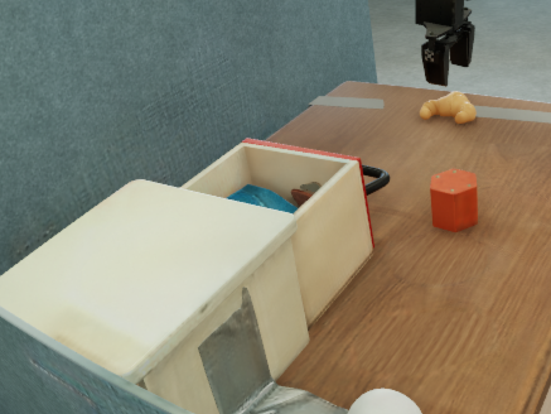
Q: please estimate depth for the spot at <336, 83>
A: Around 34.0 inches.
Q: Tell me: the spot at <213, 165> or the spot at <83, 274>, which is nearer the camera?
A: Should be the spot at <83, 274>.
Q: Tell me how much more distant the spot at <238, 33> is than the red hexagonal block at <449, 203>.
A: It's 6.8 inches farther away.
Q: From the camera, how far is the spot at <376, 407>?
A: Approximately 13.3 inches.
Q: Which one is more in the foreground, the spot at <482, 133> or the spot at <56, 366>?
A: Looks like the spot at <56, 366>.
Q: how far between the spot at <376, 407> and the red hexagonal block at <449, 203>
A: Best guess: 9.0 inches.
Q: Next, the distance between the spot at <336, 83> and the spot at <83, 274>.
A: Somewhere around 22.0 inches.
